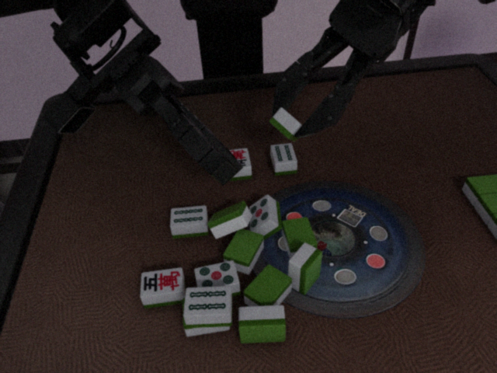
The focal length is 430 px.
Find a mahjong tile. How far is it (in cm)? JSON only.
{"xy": [231, 222], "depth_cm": 55.3}
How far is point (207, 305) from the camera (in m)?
0.452
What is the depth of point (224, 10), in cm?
76.6
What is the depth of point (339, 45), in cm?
53.0
